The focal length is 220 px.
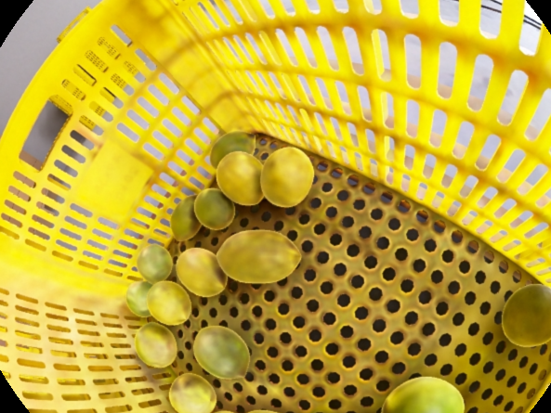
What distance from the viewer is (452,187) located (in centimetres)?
11.9

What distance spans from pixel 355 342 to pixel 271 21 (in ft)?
0.763

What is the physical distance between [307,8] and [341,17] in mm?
19

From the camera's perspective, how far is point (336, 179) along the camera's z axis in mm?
214

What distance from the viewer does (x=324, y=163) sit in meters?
0.232

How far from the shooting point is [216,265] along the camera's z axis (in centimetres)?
19.7

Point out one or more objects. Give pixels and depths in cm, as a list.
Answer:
- lemons (190, 399): 13.8 cm
- yellow crate (210, 68): 19.9 cm
- lemon (512, 305): 8.0 cm

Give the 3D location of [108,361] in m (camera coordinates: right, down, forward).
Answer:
(-0.175, 0.160, 0.144)

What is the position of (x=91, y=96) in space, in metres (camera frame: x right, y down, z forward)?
(-0.170, -0.102, 0.137)

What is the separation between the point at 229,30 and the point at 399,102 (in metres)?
0.128

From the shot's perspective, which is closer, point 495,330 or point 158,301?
point 495,330

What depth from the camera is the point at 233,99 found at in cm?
24.1

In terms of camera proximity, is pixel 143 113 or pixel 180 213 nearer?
pixel 143 113

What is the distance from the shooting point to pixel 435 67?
6.3 cm

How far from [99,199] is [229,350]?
199 mm

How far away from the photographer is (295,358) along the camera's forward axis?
0.161 m

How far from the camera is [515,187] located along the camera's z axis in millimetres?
70

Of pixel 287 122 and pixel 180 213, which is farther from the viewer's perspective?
pixel 180 213
